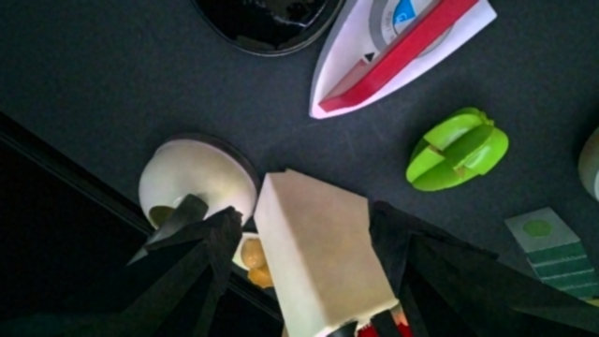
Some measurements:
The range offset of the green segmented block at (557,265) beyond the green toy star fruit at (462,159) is 2 inches.
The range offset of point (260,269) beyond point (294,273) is 6 inches.
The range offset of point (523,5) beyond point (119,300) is 4 inches.
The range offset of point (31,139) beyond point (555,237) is 4 inches.
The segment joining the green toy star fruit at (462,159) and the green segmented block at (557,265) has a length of 6 inches.
